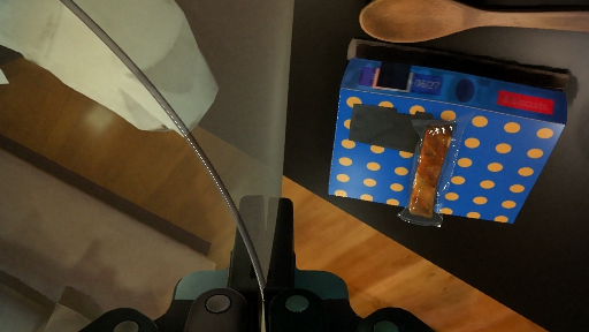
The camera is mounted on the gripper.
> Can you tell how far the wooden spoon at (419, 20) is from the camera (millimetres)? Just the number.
507
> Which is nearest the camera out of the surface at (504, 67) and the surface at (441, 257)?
surface at (504, 67)
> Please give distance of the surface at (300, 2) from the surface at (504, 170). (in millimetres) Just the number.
244
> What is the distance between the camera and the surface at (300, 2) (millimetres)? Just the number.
521
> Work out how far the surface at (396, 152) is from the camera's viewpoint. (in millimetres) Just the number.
573
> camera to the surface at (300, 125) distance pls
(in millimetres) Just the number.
625
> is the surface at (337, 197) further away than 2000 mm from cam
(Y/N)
N
